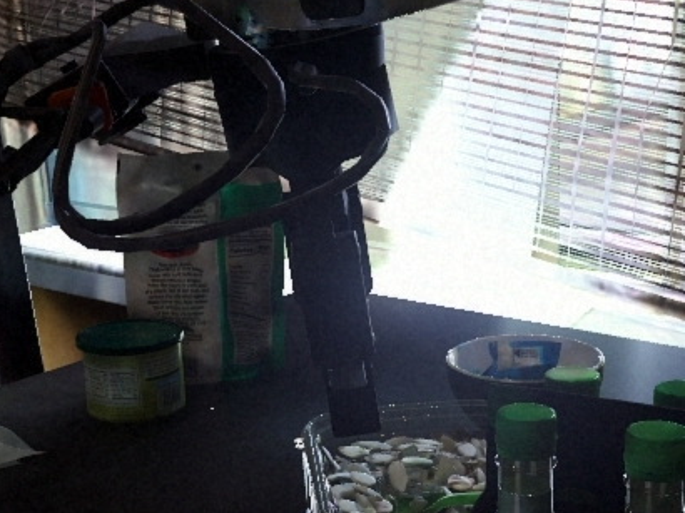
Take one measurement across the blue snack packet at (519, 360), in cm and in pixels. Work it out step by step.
Actual size ≈ 4.4 cm
Endpoints: (493, 360), (557, 360)
Size in the image = 557 − 493 = 64 px
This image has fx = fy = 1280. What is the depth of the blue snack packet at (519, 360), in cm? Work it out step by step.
Distance = focal length × actual size / size in the image = 1280 × 4.4 / 64 = 88.0 cm
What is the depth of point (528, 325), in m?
1.250
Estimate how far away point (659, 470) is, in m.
0.507
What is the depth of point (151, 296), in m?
1.101
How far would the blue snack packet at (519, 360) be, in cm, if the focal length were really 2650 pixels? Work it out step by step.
Distance = focal length × actual size / size in the image = 2650 × 4.4 / 64 = 182.2 cm
